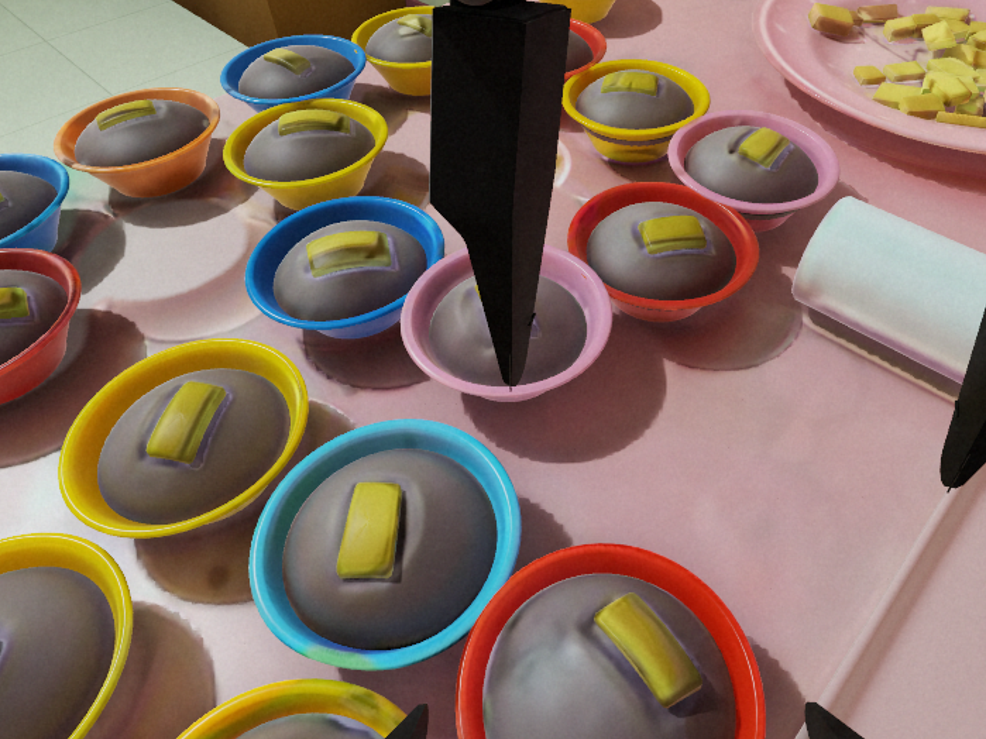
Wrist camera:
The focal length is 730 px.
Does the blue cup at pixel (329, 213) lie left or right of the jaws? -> For alignment with the blue cup at pixel (329, 213), the direction of travel is left.
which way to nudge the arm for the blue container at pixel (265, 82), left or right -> From the hand's current position, the blue container at pixel (265, 82) is to the left.
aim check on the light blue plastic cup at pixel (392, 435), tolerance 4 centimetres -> No
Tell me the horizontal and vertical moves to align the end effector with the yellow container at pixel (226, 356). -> The end effector points straight at the yellow container at pixel (226, 356) after shifting 13.4 centimetres left and 7.0 centimetres up.
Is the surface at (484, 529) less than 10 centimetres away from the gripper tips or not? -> Yes
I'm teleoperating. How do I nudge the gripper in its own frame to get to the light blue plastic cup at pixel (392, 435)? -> In the end effector's own frame, reaching the light blue plastic cup at pixel (392, 435) takes a move of 6.8 centimetres left, 4.8 centimetres up and 6.2 centimetres forward.
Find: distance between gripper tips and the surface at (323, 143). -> The Euclidean distance from the gripper fingertips to the surface at (323, 143) is 26.6 centimetres.
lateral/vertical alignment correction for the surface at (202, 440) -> In the wrist camera view, aligning the jaws with the surface at (202, 440) takes a move of 12.6 centimetres left and 4.8 centimetres up.
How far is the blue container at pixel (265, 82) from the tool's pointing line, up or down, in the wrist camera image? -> The up/down move of the end effector in its own frame that lines it up with the blue container at pixel (265, 82) is 19.8 centimetres up.
